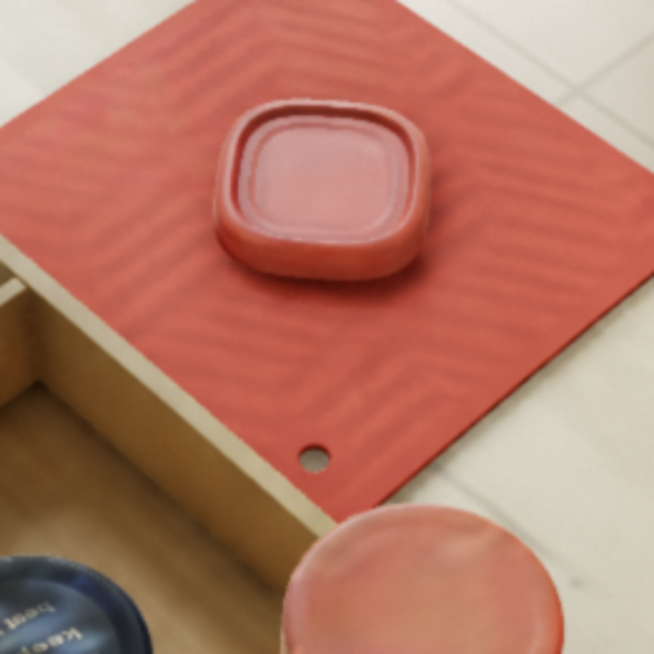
<question>Which one's nearer, point (472, 542) or point (16, 454)?</question>
<answer>point (472, 542)</answer>
<question>Which one's nearer, point (439, 552) or the red lid at (276, 211)?</question>
<answer>point (439, 552)</answer>
<question>What distance separates point (555, 319) from the camera in cm? Number only.</question>
<answer>60.7</answer>
<question>Is point (3, 214) more distant from the camera than 30 cm?</question>
<answer>yes</answer>
